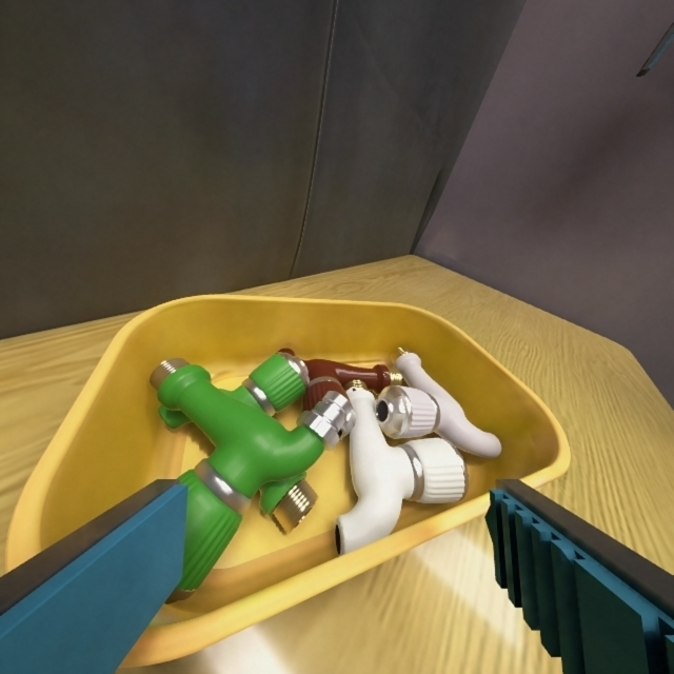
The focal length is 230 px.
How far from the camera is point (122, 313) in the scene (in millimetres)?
216

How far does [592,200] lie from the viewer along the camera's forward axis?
0.464 metres

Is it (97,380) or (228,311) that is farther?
(228,311)

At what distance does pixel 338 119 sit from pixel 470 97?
422 mm

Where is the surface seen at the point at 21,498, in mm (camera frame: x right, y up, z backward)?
(-85, -44, -62)

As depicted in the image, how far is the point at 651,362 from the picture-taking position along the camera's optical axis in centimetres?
49.6

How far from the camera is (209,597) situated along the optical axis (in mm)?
93

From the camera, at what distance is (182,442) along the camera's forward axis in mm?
137

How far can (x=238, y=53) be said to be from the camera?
0.179 metres

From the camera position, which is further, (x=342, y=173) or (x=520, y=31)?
(x=520, y=31)

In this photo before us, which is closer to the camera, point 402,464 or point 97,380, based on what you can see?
point 97,380

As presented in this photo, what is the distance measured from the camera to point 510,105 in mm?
483

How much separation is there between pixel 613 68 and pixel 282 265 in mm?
672

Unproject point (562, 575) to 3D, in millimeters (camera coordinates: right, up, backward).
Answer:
(37, -39, -37)

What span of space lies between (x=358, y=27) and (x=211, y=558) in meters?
0.438

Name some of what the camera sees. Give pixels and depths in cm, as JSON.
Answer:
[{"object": "white faucet", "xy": [415, 466], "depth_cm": 12.8}, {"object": "green faucet", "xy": [242, 451], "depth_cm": 9.8}]

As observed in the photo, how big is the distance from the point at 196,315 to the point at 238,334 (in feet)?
0.105

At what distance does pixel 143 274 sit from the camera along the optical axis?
0.211 m
